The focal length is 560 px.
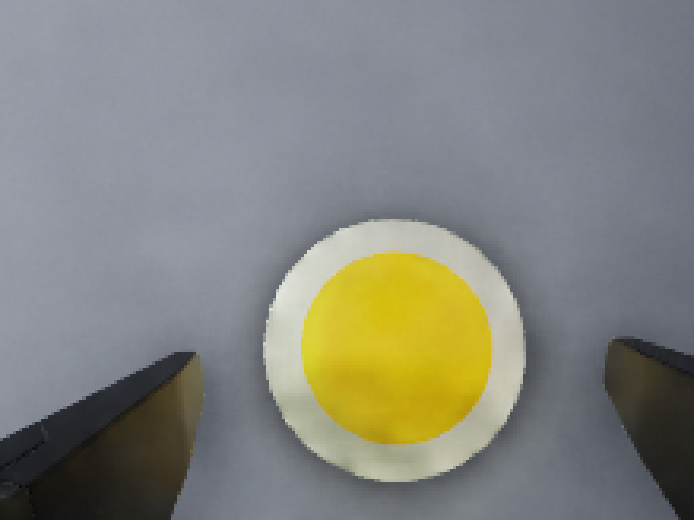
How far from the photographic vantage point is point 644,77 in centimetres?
14.1

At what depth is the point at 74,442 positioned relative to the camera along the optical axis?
0.219ft

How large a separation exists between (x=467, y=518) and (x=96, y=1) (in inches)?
6.07

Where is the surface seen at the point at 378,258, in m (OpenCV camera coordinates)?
(0.007, 0.000, 0.124)

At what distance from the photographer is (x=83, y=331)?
0.131 m

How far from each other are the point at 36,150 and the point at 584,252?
0.441 feet

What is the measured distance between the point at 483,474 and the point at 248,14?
0.125 metres

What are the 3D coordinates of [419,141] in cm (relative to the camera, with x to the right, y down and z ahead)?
(1.8, -2.9, 13.9)

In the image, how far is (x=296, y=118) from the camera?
0.140 m

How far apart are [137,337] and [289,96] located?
2.70 inches

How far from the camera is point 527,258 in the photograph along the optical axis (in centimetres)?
13.3

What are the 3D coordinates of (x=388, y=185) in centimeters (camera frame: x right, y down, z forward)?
(1.0, -1.8, 13.7)

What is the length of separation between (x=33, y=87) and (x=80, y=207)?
0.034 meters

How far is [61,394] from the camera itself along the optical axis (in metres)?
0.128

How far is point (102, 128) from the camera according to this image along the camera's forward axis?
5.51 inches

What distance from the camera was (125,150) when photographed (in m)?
0.139

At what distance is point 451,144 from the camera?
138 millimetres
